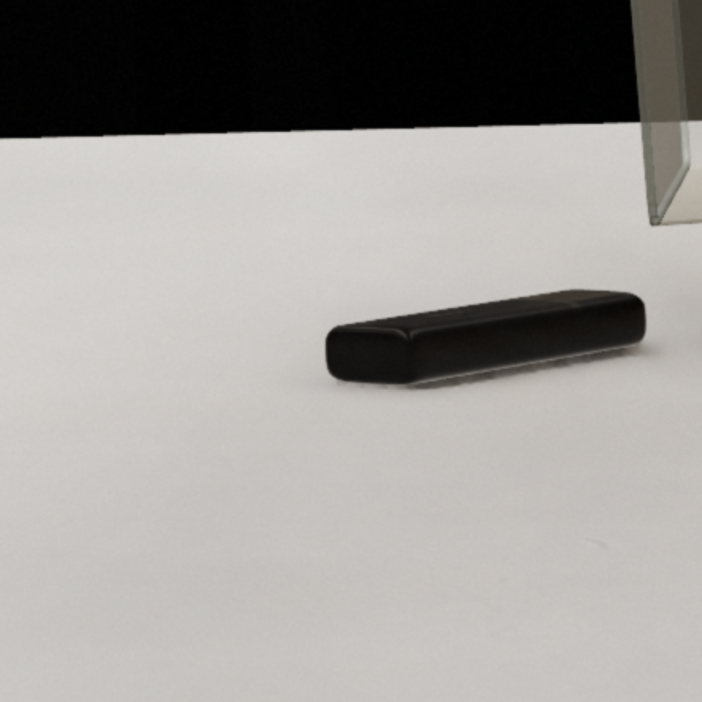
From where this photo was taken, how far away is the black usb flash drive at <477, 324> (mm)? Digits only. 676
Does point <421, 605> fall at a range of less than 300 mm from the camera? no
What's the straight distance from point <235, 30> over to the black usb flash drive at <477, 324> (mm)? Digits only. 1329
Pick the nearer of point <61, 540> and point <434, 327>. point <61, 540>
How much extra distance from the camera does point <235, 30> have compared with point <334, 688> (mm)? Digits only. 1551
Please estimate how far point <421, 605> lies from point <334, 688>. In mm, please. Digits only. 46
